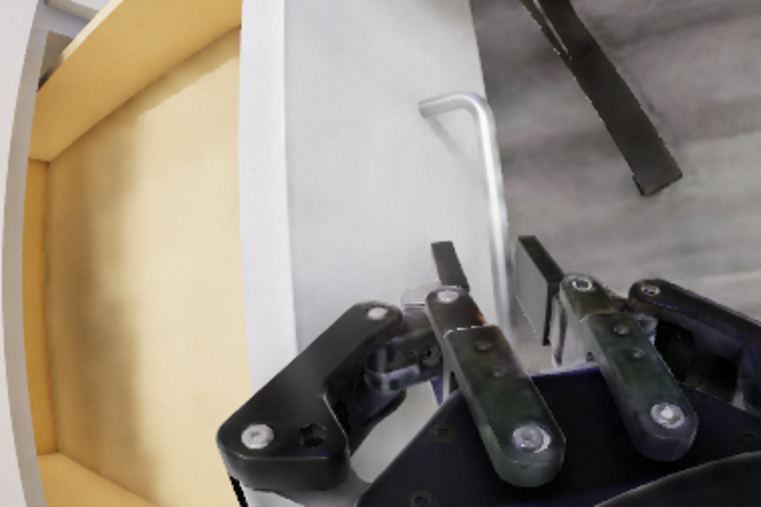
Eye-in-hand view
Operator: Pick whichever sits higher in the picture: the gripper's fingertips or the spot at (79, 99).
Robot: The spot at (79, 99) is higher in the picture.
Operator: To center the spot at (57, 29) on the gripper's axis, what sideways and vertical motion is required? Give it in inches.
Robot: Go 11.7 in to the left and 4.3 in up.
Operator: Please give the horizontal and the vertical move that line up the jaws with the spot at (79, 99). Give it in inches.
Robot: It needs 12.3 in to the left and 1.8 in up.
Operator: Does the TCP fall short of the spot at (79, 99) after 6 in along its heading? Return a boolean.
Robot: true
